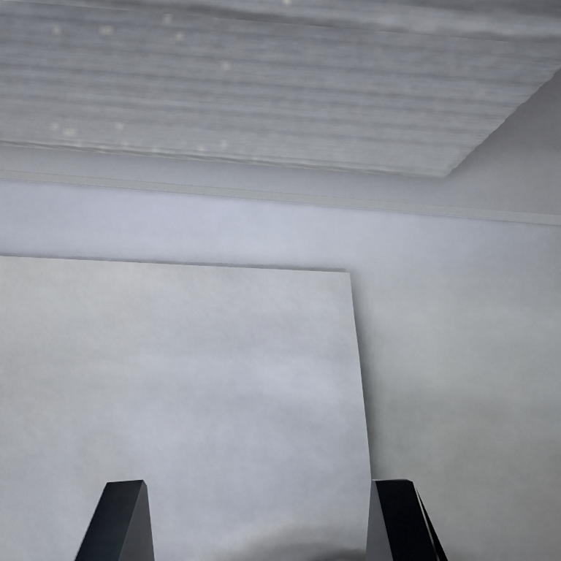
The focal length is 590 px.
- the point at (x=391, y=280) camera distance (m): 0.18
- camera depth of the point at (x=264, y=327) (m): 0.17
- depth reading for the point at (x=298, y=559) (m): 0.17
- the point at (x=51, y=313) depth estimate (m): 0.17
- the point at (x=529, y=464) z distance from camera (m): 0.17
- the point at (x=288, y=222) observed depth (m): 0.18
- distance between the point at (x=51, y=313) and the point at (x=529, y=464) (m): 0.15
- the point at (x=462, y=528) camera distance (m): 0.17
